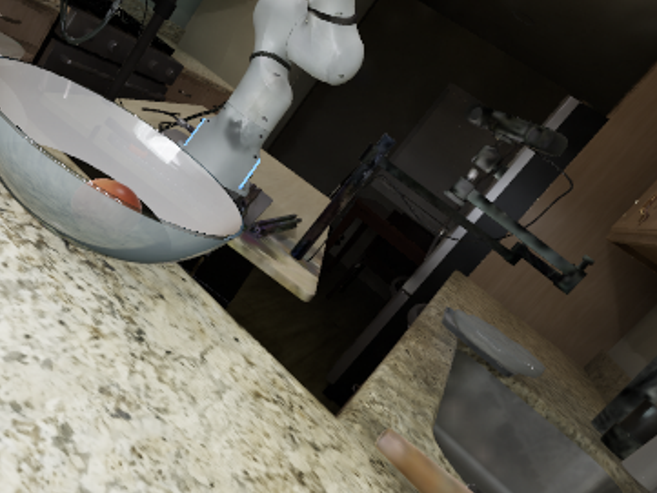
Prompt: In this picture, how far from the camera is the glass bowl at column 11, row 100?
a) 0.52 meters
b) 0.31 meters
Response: a) 0.52 meters

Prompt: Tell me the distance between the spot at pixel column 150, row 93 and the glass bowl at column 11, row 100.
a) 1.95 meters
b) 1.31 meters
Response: a) 1.95 meters

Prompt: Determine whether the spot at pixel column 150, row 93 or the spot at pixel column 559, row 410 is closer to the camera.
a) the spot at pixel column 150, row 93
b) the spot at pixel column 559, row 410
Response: b) the spot at pixel column 559, row 410

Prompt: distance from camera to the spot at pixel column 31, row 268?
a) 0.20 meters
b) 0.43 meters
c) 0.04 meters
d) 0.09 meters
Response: b) 0.43 meters

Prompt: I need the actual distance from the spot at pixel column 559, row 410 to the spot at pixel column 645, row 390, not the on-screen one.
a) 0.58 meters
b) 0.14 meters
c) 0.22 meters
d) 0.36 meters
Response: c) 0.22 meters

